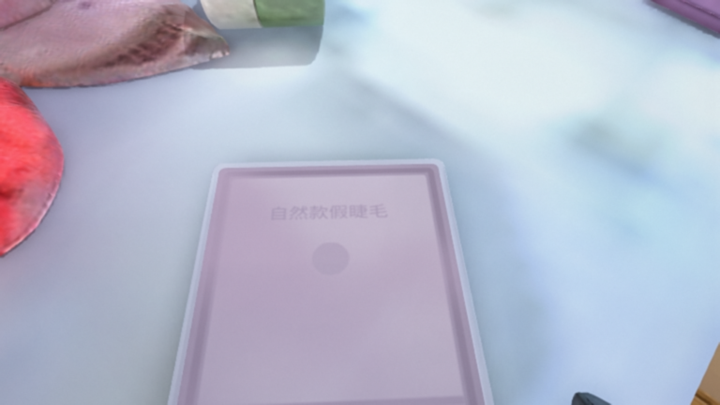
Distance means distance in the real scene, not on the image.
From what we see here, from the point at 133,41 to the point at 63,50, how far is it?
0.027 meters

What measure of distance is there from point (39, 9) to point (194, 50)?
0.232ft

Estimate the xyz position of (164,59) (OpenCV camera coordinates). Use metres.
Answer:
(-0.081, -0.059, 0.187)

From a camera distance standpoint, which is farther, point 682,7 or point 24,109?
point 682,7

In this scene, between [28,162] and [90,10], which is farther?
[90,10]

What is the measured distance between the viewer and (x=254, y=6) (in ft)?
0.580

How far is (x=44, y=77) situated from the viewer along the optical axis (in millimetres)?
178

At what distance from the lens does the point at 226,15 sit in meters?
0.180

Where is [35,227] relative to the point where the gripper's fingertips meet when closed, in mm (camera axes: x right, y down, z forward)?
(-97, -38, 51)

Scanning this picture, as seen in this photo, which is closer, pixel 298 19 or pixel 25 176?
pixel 25 176

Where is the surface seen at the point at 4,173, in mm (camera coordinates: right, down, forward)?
(-112, -9, 143)

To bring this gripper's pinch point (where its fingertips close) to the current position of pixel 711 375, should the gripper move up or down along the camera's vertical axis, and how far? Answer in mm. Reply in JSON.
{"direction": "down", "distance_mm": 59}

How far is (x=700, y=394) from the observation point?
19.5 centimetres

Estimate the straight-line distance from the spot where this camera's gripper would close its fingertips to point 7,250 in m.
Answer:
0.115

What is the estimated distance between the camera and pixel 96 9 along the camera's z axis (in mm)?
199

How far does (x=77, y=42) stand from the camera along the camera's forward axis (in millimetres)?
186

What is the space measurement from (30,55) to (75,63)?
19mm

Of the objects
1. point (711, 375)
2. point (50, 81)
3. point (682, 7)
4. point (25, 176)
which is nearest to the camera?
point (25, 176)

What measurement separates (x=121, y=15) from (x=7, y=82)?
0.053 m

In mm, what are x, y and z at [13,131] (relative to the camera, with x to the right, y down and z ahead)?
(-117, -24, 153)

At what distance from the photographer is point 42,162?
0.493ft

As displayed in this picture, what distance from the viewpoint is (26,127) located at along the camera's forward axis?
0.156 metres

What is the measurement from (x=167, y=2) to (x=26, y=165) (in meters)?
0.104

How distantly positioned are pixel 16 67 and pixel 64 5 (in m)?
0.039

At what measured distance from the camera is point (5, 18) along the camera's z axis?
0.187 metres

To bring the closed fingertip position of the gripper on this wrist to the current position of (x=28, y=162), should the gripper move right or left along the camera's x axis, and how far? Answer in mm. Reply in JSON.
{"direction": "left", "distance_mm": 104}

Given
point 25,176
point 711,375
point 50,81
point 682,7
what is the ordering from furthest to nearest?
point 711,375 → point 682,7 → point 50,81 → point 25,176
